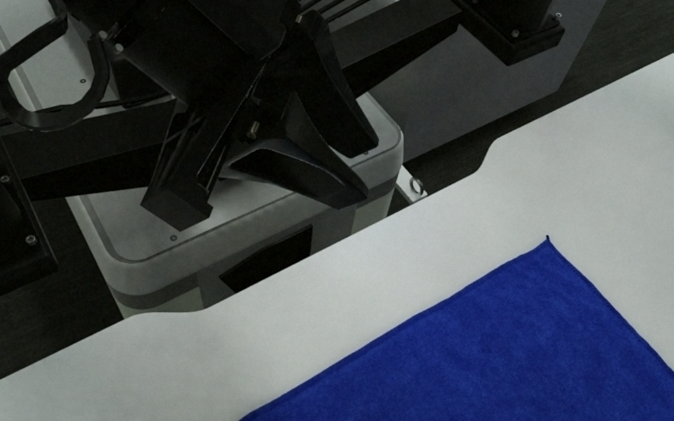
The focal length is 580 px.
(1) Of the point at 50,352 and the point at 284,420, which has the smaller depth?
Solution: point at 284,420
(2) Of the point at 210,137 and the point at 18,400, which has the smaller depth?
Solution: point at 210,137
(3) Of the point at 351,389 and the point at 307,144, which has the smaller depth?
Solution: point at 307,144
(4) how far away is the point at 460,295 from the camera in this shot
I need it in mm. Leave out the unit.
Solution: 521
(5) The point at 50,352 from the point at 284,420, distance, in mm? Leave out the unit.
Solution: 948
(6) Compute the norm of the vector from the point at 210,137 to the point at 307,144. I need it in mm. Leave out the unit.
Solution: 47
